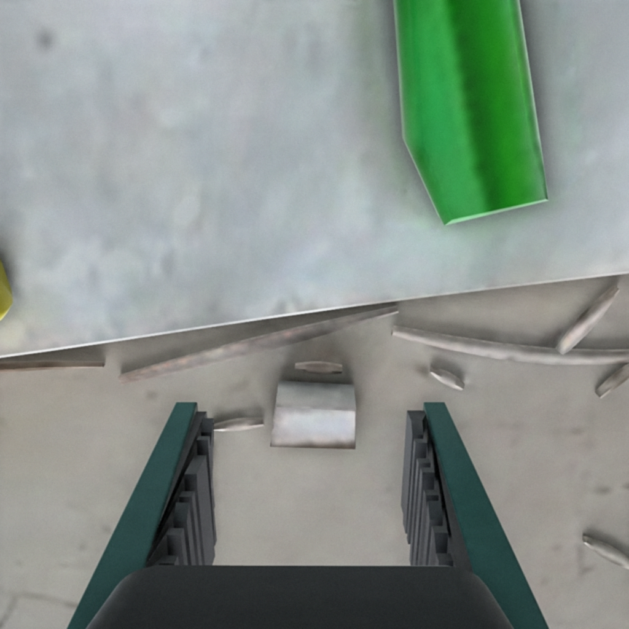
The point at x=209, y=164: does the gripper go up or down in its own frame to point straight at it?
up

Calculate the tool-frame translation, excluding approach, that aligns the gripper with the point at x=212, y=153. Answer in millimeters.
16 millimeters left, 58 millimeters up

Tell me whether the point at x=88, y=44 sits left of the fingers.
yes

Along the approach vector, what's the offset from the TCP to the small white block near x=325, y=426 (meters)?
about 0.008 meters

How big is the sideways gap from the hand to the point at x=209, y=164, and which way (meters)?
0.017 meters left

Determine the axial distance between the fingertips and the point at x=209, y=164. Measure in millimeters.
about 5 millimeters

